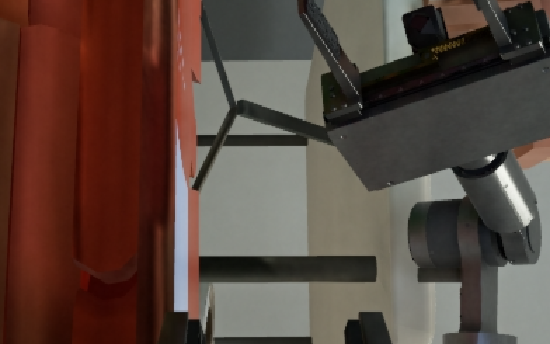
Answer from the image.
farther one between the surface at column 438, row 131 and the surface at column 128, row 239 - the surface at column 438, row 131
direct distance the surface at column 438, row 131–the surface at column 128, row 239 - 47.5 centimeters
which farther the surface at column 68, row 62 vs the surface at column 191, row 266 - the surface at column 191, row 266
